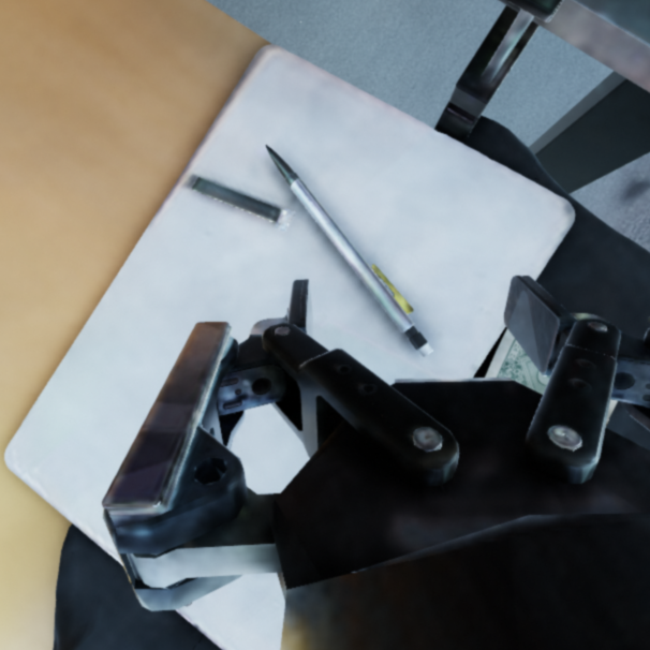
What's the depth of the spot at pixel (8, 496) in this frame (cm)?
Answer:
around 26 cm
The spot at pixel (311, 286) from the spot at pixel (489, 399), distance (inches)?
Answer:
around 6 in
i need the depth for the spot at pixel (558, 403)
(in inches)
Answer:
around 3 in
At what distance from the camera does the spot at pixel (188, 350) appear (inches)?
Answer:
around 4 in
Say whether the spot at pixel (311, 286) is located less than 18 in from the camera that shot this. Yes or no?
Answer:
yes
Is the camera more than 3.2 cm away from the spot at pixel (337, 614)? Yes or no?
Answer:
yes
